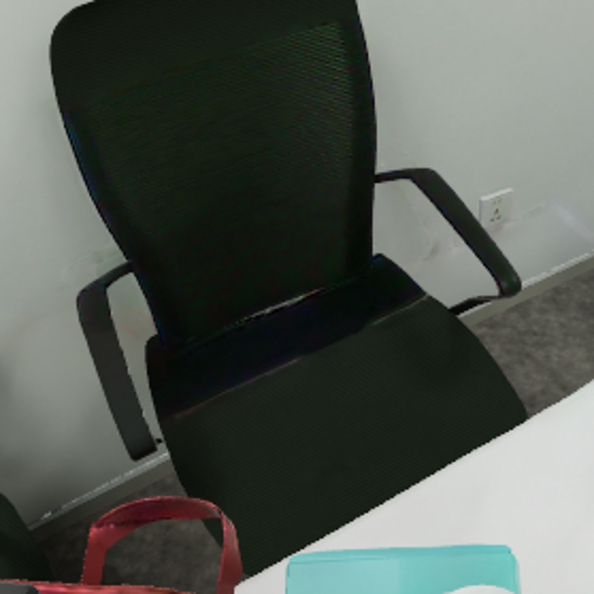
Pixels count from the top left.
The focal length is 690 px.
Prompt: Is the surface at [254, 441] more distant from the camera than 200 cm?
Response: No.

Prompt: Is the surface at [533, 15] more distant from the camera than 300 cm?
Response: No.

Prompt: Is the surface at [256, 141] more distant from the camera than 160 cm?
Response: No.

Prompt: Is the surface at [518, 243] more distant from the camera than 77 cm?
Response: Yes.

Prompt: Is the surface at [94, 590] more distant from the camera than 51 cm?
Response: No.

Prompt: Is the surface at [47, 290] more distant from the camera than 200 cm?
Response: No.

